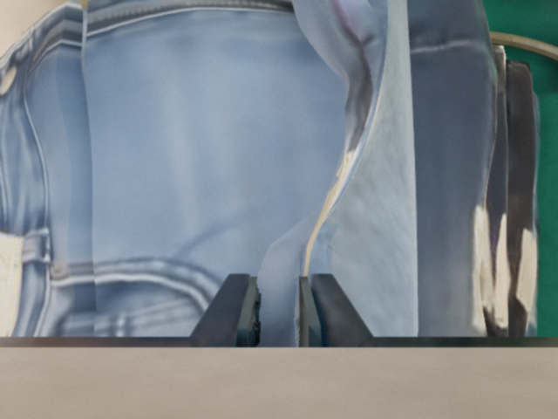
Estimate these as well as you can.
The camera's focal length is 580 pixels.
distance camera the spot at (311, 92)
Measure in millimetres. The camera is 243 mm from the spot at (311, 92).
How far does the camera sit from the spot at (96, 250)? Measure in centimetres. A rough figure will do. 23 cm.
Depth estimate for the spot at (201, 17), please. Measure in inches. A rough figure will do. Roughly 9 in.
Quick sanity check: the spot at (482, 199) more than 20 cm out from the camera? Yes
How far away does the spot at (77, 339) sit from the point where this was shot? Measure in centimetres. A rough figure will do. About 6 cm from the camera.
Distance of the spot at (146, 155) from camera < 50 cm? Yes
